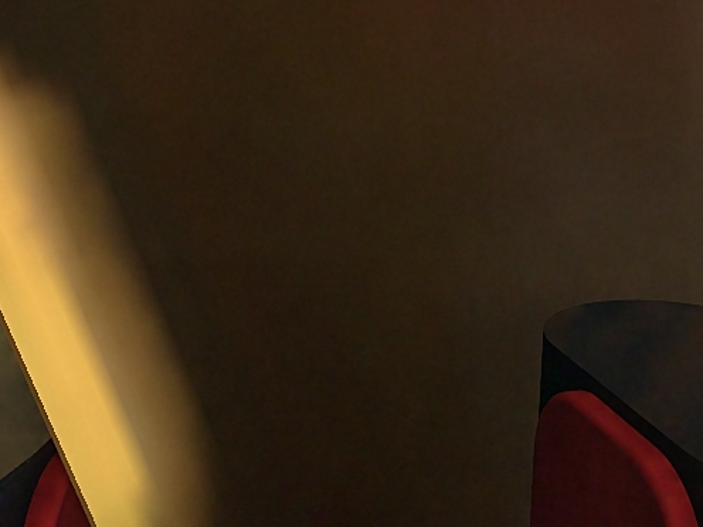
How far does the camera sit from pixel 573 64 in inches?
6.70

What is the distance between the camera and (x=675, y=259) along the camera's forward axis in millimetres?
194

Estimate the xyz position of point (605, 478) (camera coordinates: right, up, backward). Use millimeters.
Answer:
(23, -19, -98)

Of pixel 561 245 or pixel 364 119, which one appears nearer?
pixel 364 119

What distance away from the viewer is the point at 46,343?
3.42 inches

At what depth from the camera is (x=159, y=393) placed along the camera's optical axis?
0.316 ft

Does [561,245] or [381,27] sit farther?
[561,245]

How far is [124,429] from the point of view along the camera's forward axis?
93 millimetres

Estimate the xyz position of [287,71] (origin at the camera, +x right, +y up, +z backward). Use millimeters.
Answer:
(-7, 20, -114)

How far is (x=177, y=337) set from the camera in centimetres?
9.9

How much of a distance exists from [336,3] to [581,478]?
0.058 m

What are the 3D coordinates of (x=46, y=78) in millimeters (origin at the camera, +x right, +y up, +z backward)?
(-26, 16, -90)

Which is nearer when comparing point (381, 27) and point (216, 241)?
point (216, 241)

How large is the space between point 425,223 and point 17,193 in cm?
5.7

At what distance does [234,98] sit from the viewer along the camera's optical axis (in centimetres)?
10.8

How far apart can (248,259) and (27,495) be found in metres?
0.032

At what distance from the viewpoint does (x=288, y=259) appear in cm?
11.1

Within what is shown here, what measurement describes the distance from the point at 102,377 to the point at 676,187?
13.5 cm

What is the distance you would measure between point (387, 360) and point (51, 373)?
0.045m

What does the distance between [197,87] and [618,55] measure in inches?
4.02

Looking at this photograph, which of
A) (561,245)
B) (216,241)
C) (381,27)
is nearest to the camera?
(216,241)

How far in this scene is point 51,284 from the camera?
8.8cm

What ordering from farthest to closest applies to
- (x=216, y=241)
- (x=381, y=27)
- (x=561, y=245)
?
(x=561, y=245), (x=381, y=27), (x=216, y=241)
